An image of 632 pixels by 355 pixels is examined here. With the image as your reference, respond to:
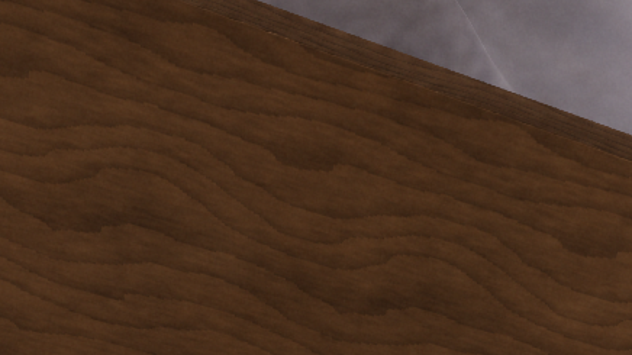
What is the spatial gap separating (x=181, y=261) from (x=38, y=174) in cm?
3.5

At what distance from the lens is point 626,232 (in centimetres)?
23.3

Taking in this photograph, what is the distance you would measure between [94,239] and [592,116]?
0.190 metres

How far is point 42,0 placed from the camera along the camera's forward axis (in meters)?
0.214

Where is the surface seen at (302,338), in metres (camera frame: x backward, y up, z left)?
(-0.244, -0.035, 0.003)

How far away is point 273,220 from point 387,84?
38 millimetres

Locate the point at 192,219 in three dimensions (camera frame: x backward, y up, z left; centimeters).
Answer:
(-23.2, -0.9, 2.6)

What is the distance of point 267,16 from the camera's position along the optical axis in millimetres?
225

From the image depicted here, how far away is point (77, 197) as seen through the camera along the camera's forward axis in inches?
9.07

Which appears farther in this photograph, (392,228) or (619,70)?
(619,70)

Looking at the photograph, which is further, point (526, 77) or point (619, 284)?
point (526, 77)

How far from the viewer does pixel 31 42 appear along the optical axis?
21.7 cm

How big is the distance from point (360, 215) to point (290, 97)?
0.097ft

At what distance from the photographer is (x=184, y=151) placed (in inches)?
8.91

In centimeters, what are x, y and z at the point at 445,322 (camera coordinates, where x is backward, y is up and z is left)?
(-24.2, -3.2, -2.8)

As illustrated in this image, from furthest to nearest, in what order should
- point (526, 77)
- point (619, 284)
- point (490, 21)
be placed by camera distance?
point (490, 21) → point (526, 77) → point (619, 284)

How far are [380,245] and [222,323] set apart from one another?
0.039 meters

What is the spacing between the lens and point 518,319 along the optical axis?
242 millimetres

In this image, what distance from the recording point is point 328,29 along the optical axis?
0.233 m

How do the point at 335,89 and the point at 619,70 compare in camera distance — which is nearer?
the point at 335,89

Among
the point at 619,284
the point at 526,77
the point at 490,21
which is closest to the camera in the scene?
the point at 619,284

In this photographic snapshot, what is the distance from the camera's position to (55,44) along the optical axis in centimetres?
21.7

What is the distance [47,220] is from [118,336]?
0.031m
